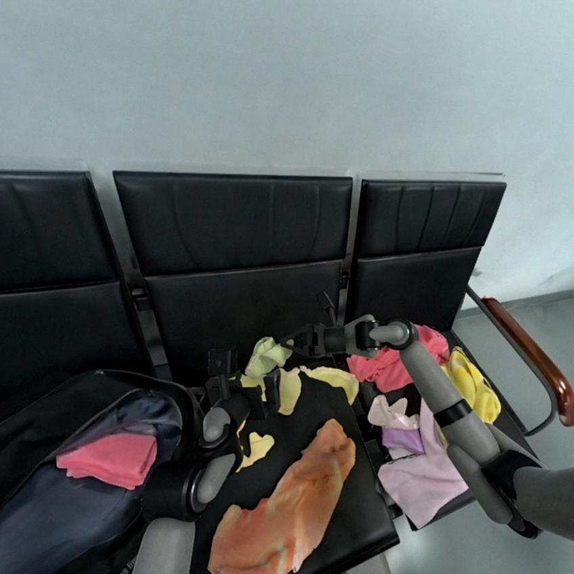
I'd like the distance from the camera to the orange towel located at [300, 527]. A rough figure will do.
=> ~0.60 m
I need to know which is nearer the camera, the pale yellow towel located at [325, 374] or the purple towel located at [414, 439].
=> the purple towel
Tell me the distance from the camera to the folded pink towel located at [97, 458]. A rough figure will do.
=> ~0.65 m
